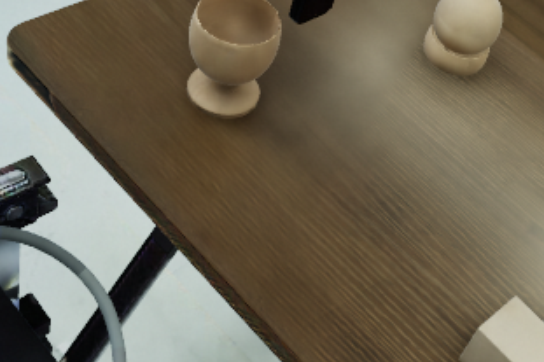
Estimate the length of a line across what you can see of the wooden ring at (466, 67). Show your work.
Actual size ≈ 4.1 cm
Opposite edges: (423, 42), (482, 66)
Size in pixels = √((482 - 423)² + (66 - 42)²) = 64 px
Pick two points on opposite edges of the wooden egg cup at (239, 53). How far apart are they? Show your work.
Actual size ≈ 4.5 cm
Opposite edges: (190, 52), (276, 55)
Size in pixels = √((276 - 190)² + (55 - 52)²) = 86 px
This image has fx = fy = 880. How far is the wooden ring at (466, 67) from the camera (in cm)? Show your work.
Depth = focal length · actual size / size in pixels = 880 · 4.1 / 64 = 56.4 cm
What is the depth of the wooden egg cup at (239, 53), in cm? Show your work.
Depth = focal length · actual size / size in pixels = 880 · 4.5 / 86 = 46.0 cm
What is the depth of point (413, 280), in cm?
44.2
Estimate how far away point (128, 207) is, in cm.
126.6
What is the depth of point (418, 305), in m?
0.43
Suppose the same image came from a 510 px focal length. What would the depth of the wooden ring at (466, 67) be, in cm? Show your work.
Depth = focal length · actual size / size in pixels = 510 · 4.1 / 64 = 32.7 cm
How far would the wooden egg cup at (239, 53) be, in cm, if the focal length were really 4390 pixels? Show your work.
Depth = focal length · actual size / size in pixels = 4390 · 4.5 / 86 = 229.7 cm
